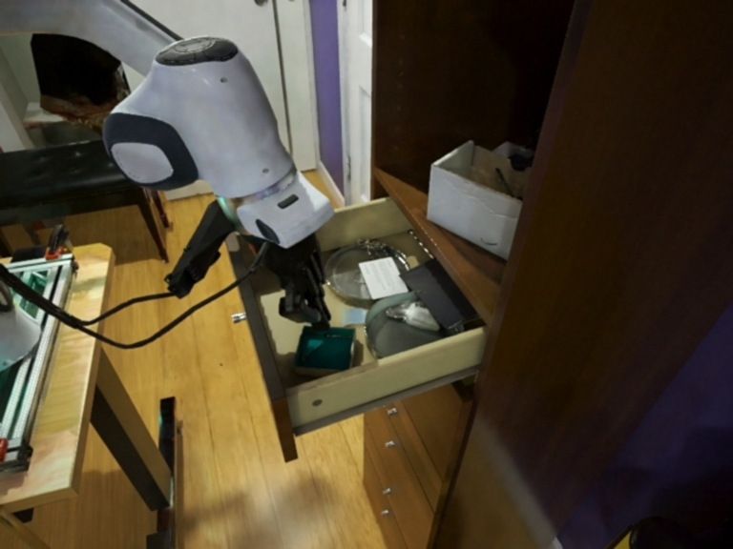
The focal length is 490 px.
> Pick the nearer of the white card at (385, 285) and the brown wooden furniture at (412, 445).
The white card
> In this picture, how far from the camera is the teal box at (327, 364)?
Roughly 62.4 centimeters
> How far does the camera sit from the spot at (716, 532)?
Roughly 69.1 centimeters
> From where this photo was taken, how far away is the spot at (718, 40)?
Roughly 35.8 centimeters
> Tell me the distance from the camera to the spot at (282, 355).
Roughly 63.9 centimeters
